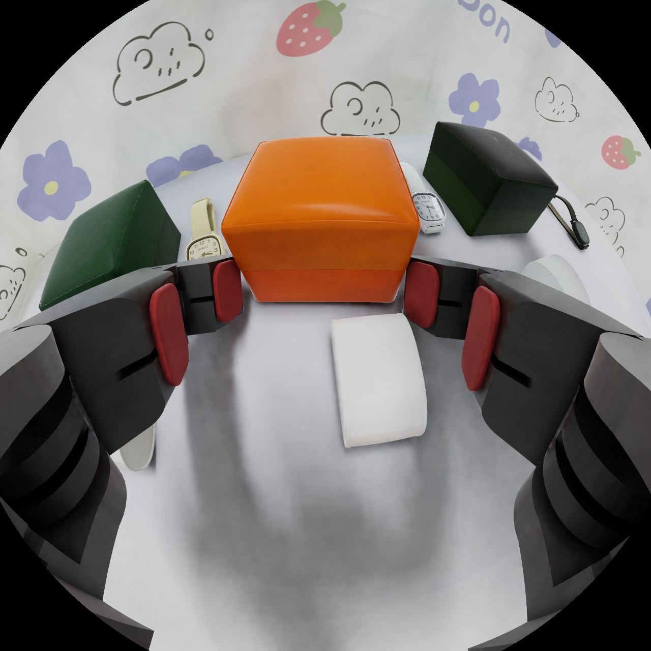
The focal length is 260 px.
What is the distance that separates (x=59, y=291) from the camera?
0.11m

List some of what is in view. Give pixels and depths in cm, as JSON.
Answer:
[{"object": "pale yellow-green wristwatch", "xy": [210, 245], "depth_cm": 18.1}, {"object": "black wristwatch", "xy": [579, 239], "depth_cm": 20.1}]

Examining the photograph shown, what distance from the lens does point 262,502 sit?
128 millimetres

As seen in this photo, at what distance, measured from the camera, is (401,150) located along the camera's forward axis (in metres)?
0.27

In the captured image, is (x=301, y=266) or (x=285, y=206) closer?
(x=285, y=206)

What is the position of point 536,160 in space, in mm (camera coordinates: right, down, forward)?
(426, -332, 310)

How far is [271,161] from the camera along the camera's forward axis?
13.0cm

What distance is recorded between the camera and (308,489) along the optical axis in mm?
132

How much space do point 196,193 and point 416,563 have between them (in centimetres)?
40.0

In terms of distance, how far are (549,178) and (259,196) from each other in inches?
10.31

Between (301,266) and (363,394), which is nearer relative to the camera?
(363,394)

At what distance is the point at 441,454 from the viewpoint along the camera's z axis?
13.7cm

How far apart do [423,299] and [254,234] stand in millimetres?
94

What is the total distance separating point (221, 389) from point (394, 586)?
7.14 inches

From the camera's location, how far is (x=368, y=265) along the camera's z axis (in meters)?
0.14

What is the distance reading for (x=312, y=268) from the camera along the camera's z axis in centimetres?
14.1

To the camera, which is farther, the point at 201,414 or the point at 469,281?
the point at 201,414

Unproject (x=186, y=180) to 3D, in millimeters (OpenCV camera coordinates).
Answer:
(-181, -188, 261)
